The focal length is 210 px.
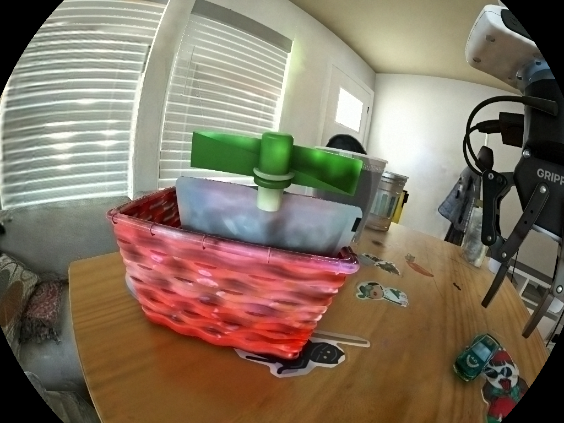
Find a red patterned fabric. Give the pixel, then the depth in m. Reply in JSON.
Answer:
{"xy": [56, 285], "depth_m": 0.487}

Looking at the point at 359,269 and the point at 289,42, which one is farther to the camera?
the point at 289,42

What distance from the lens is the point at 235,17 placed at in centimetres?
96.8

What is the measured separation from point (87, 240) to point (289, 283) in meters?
1.09

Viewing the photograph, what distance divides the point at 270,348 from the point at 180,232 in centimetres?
9.1

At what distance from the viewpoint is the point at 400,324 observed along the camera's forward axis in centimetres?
15.1

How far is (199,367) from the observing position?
9.6 cm

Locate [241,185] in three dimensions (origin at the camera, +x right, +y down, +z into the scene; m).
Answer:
(-0.016, -0.010, 0.080)

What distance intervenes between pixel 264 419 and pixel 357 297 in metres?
0.15

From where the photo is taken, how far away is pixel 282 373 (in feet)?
0.34

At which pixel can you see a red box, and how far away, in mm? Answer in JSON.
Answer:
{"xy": [223, 273], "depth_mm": 89}

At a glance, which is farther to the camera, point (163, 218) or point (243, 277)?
point (163, 218)

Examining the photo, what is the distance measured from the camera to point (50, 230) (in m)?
0.52

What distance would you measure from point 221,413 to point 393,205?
422mm

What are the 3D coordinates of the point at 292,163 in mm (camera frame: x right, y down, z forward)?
(4, -17, 73)

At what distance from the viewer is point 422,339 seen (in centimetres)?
13.1

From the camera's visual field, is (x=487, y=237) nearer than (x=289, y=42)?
Yes

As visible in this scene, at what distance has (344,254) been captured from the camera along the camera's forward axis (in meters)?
0.09

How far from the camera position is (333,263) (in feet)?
0.26
